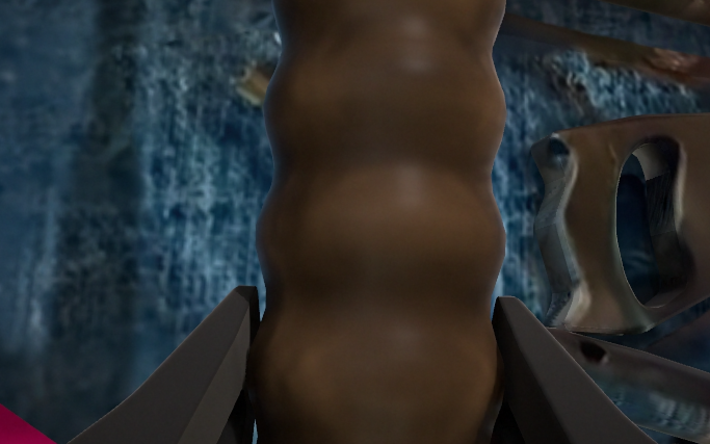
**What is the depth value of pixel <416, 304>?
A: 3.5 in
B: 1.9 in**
A: 3.5 in

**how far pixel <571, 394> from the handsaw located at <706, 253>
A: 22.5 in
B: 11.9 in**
B: 11.9 in

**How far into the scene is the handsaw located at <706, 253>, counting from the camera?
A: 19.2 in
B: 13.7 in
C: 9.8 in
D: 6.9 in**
B: 13.7 in

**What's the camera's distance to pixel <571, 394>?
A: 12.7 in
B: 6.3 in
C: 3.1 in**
C: 3.1 in

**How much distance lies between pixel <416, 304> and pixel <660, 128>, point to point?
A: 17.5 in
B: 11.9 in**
B: 11.9 in

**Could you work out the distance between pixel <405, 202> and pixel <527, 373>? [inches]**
1.0 in

